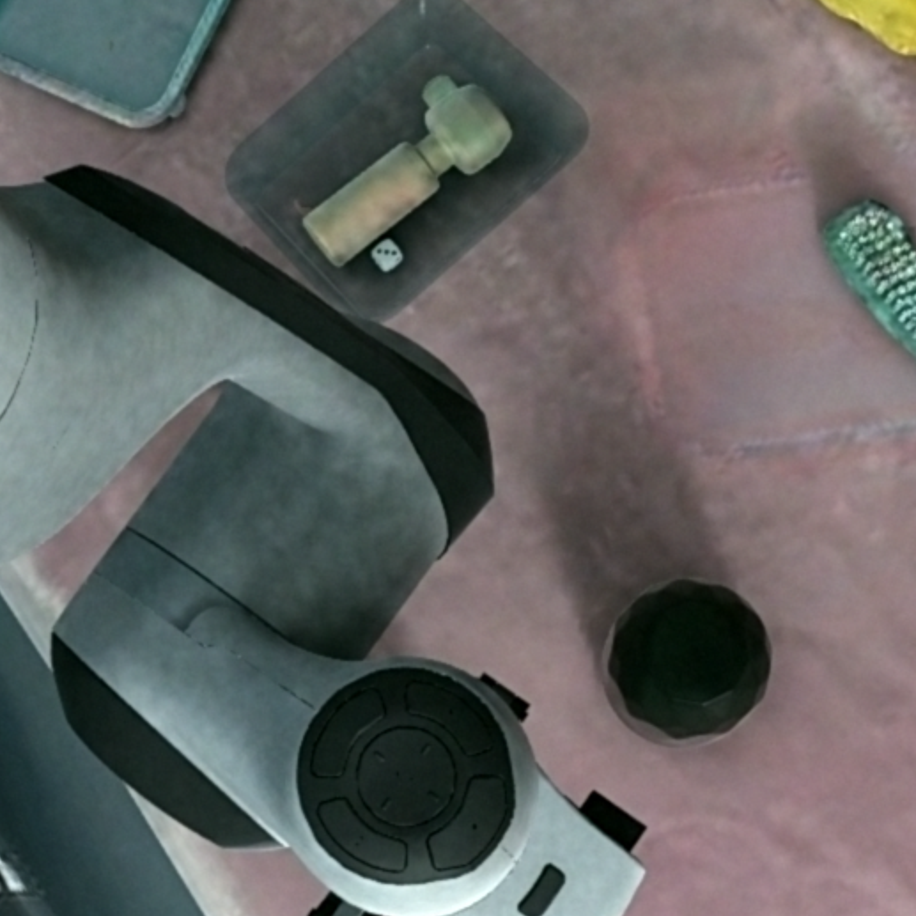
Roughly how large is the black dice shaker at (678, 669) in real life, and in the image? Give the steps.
Real size ≈ 8.2 cm
Edges: (624, 724), (747, 601)
Apparent size = √((747 - 624)² + (724 - 601)²) = 174 px
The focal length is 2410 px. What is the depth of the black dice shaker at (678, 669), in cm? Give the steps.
Distance from the camera = focal length · real size / apparent size = 2410 · 8.2 / 174 = 113.6 cm
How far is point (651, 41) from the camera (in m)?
1.178
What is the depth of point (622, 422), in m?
1.149
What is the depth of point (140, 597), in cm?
80.9
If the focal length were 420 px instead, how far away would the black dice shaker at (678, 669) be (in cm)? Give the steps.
Distance from the camera = focal length · real size / apparent size = 420 · 8.2 / 174 = 19.8 cm
